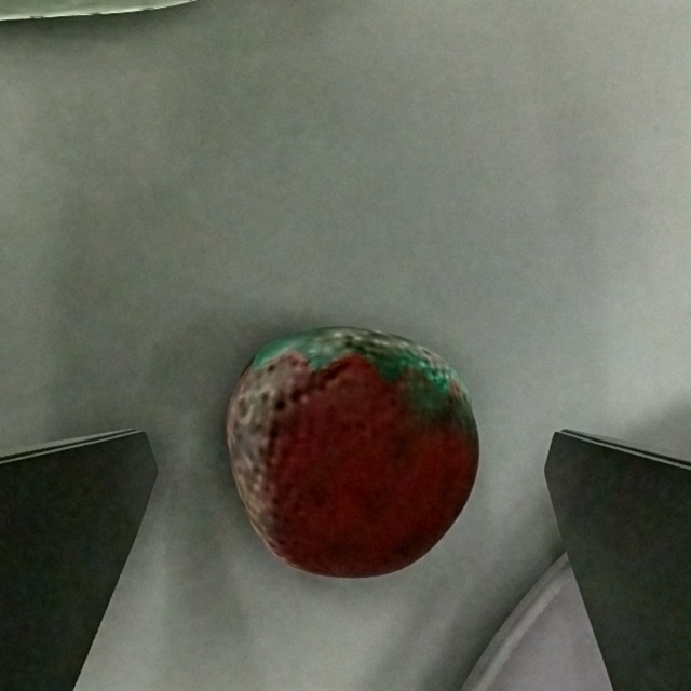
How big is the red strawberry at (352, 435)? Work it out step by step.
True size ≈ 4.4 cm
Opposite edges: (352, 327), (352, 578)
Size in pixels = 578 - 327 = 251 px
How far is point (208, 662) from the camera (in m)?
0.13
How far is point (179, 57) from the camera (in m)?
0.14
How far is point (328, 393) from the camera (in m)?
0.10
